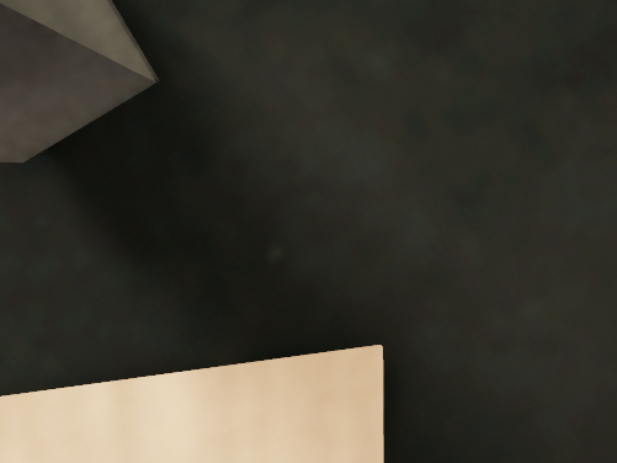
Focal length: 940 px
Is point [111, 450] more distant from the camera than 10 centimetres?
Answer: Yes
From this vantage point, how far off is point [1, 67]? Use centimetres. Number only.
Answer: 16.6
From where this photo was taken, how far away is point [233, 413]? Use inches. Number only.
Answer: 10.4
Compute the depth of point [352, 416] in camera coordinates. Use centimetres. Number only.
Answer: 26.3
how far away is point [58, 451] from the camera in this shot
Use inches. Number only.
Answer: 10.5
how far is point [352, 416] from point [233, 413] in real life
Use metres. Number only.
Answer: 0.033
